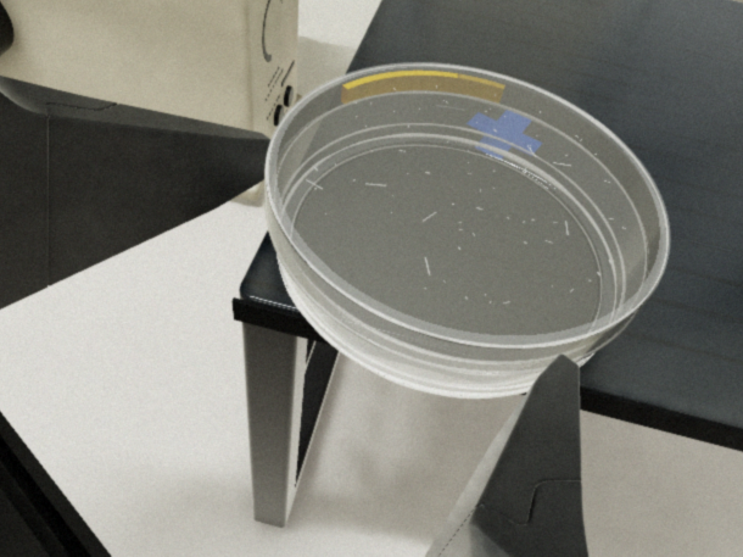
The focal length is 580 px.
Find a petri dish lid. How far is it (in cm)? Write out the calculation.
Position in the image: (519, 221)
Edge pixels: (265, 160), (662, 275)
Size in pixels = sqrt((662 - 265)**2 + (275 - 160)**2) = 413 px
Physical size ~ 8.8 cm
Depth = focal length * physical size / size in pixels = 580 * 8.8 / 413 = 12.4 cm
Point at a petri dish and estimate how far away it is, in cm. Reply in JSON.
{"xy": [425, 371], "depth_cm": 11.1}
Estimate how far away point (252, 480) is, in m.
0.207
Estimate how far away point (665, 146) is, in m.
0.190
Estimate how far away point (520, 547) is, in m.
0.061
